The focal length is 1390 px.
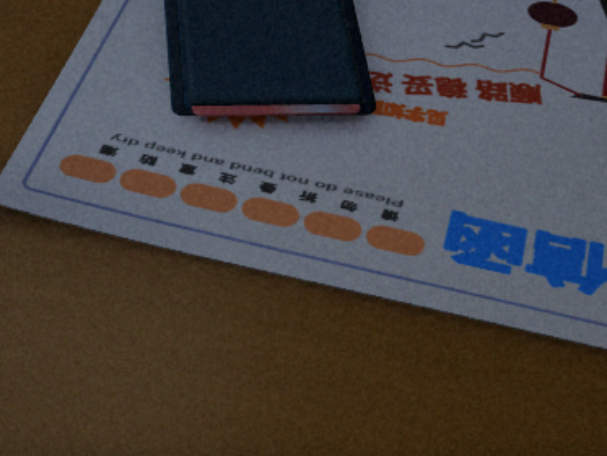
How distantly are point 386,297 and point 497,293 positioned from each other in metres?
0.031

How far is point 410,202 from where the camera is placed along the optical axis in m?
0.411

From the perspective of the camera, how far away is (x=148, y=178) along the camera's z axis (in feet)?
1.341

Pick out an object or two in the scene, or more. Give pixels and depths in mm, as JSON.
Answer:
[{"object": "blue card holder", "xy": [248, 64], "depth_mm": 442}]

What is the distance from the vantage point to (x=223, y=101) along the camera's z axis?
0.429m

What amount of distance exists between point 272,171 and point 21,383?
0.342 ft

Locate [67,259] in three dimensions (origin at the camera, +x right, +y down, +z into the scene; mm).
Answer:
(-66, 9, 387)

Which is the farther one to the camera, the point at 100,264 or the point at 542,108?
the point at 542,108

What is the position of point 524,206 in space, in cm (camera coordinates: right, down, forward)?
(6.6, -0.6, 41.5)

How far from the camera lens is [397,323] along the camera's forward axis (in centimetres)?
38.1

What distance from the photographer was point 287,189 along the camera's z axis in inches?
16.17

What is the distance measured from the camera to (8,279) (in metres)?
0.380

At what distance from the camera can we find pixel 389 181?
417 mm

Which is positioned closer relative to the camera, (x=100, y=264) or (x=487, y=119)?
(x=100, y=264)

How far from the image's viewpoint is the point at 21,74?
0.443 meters

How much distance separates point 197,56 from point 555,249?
129 mm

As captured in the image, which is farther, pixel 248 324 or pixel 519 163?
pixel 519 163

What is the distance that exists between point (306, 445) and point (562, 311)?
0.086 m
